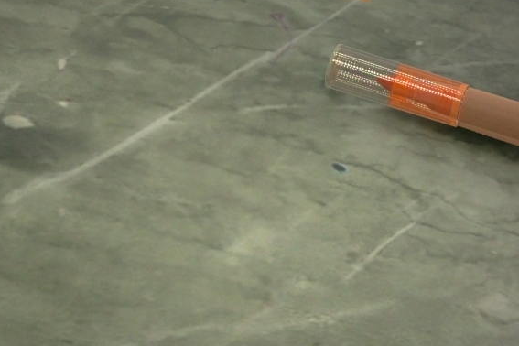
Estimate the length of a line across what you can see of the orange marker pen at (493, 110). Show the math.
True size ~ 1.2 cm
Edge pixels: (486, 135), (498, 96)
Size in the image = sqrt((498 - 486)**2 + (135 - 96)**2) = 41 px
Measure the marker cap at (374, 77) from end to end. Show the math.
True size ~ 3.9 cm
Edge pixels: (328, 63), (459, 105)
Size in the image = sqrt((459 - 328)**2 + (105 - 63)**2) = 138 px
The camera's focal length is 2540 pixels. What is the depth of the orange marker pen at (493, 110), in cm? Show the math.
Distance = focal length * true size / size in the image = 2540 * 1.2 / 41 = 74.3 cm
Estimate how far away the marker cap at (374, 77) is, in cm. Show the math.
Distance = focal length * true size / size in the image = 2540 * 3.9 / 138 = 71.8 cm
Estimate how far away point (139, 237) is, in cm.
68.7
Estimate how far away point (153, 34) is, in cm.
75.1
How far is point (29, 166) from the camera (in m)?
0.71
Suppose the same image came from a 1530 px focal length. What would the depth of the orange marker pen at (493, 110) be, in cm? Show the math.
Distance = focal length * true size / size in the image = 1530 * 1.2 / 41 = 44.8 cm
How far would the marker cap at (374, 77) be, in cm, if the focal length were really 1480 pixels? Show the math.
Distance = focal length * true size / size in the image = 1480 * 3.9 / 138 = 41.8 cm
